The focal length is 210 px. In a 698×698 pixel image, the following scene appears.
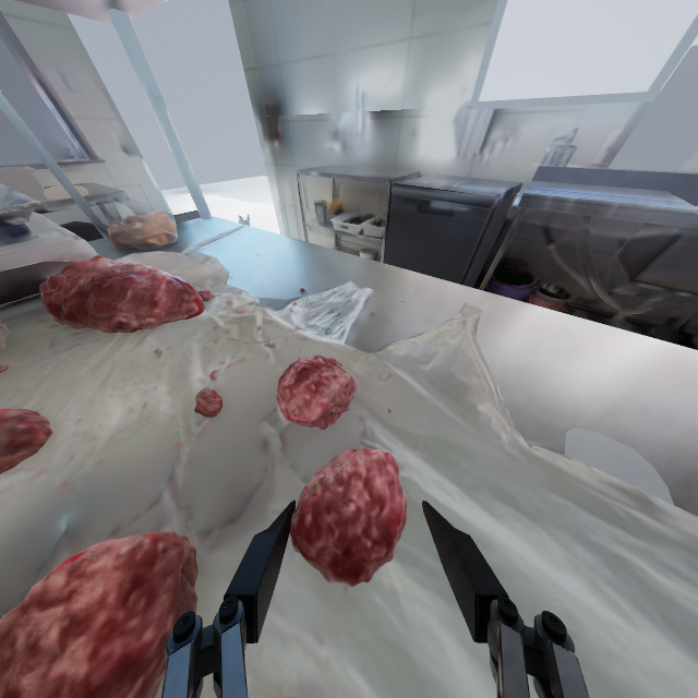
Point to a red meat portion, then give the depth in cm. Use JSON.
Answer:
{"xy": [340, 542], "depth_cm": 11.2}

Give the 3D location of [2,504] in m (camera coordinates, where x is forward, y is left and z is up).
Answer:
(0.162, 0.273, -0.122)

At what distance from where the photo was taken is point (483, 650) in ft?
0.379

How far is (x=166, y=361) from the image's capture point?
265mm

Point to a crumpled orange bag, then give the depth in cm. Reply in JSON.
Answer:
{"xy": [131, 231], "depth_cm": 51.9}

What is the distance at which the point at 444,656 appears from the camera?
0.380 feet

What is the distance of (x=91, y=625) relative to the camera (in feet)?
0.310

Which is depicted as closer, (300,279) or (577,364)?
(577,364)

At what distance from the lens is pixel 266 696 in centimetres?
10.6

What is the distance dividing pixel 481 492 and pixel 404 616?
0.099m

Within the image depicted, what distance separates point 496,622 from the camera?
0.240 ft

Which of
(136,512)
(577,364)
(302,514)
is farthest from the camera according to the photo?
(577,364)

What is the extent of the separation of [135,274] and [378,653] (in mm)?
491

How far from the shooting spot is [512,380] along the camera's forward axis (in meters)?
0.251

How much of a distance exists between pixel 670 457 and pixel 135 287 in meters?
0.640

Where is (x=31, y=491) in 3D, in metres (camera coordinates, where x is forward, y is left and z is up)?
(0.169, 0.260, -0.117)

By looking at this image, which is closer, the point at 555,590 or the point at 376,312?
the point at 555,590

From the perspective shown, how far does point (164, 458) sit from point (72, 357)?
23.4 centimetres

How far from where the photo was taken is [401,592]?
0.133 metres
